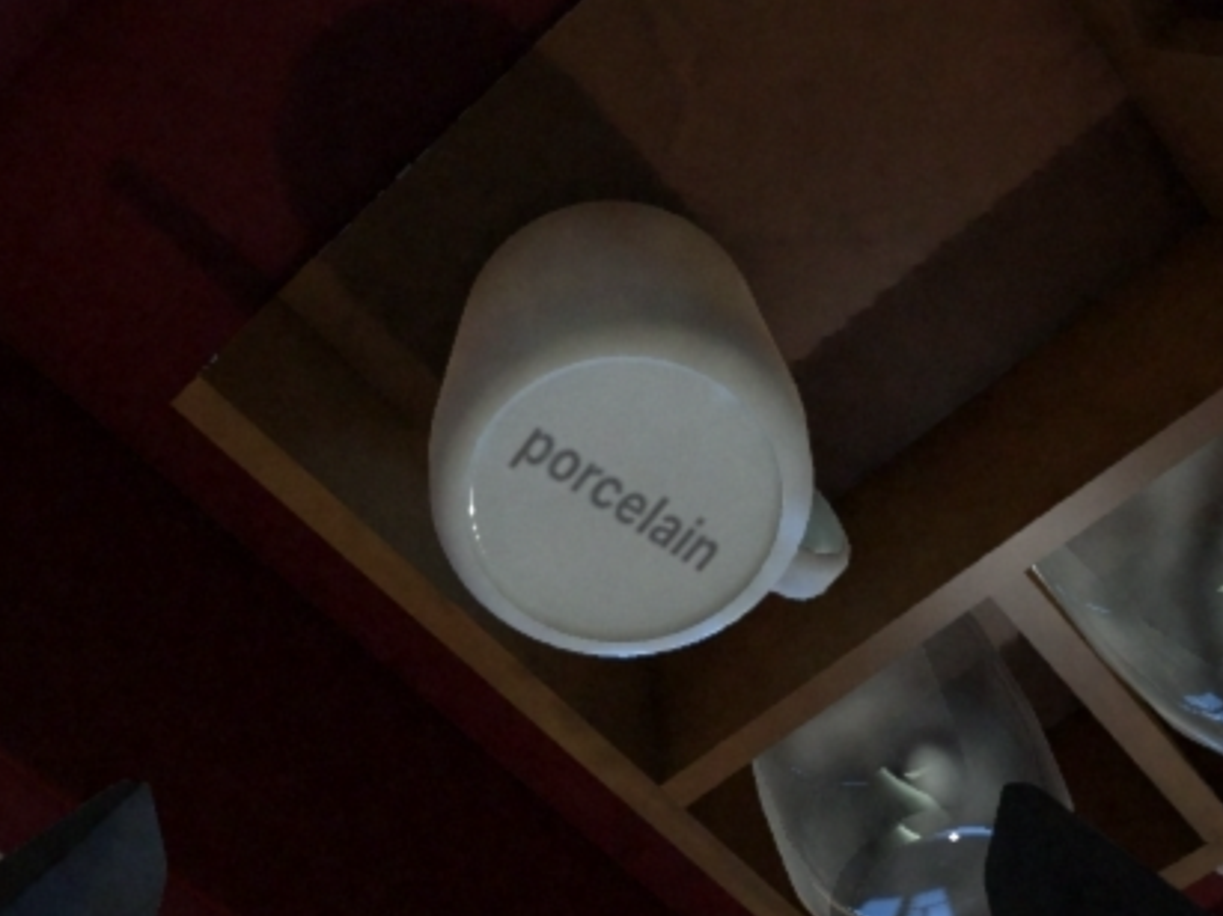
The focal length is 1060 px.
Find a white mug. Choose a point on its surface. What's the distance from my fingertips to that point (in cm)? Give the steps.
Where the fingertips would meet: pixel (571, 826), depth ≈ 11.3 cm
White mug: pixel (647, 426), depth ≈ 18.9 cm
Forward = object depth - fingertip depth = 18.9 - 11.3 = 7.6 cm
Right of the fingertips ≈ 1.1 cm
Down from the fingertips ≈ -4.2 cm
Total distance = √(forward² + right² + down²) = √(7.6² + 1.1² + (-4.2)²) = 8.8 cm
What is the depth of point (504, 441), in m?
0.19
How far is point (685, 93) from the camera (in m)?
0.25
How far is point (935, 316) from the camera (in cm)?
27.5
